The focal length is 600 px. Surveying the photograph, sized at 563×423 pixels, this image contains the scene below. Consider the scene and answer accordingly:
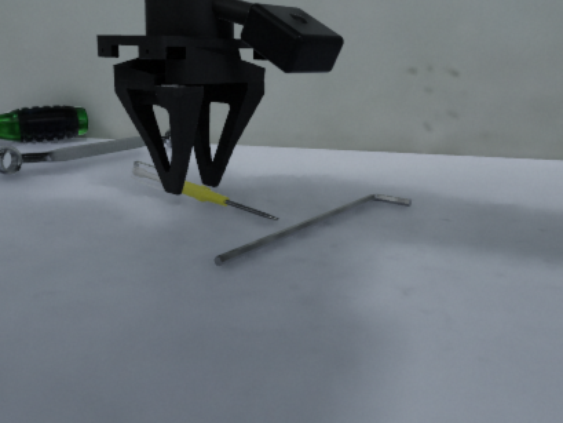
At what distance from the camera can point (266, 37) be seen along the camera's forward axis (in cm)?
31.7

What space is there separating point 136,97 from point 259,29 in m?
0.11

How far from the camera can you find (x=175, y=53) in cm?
35.2

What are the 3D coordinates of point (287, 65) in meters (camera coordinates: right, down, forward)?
(0.003, -0.077, 0.312)

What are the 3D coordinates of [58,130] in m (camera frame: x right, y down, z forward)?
(-0.231, -0.085, 0.619)

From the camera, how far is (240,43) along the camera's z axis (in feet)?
1.24

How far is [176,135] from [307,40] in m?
0.11

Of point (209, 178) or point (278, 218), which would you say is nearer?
point (278, 218)

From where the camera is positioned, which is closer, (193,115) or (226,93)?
(193,115)

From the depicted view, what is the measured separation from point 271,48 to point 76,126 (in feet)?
1.23

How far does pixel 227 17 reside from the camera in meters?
0.35

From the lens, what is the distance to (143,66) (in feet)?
1.26

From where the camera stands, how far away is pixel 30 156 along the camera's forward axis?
0.48 metres

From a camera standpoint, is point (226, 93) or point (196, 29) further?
point (226, 93)

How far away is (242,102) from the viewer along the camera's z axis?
392mm

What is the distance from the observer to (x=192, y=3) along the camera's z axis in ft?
1.17
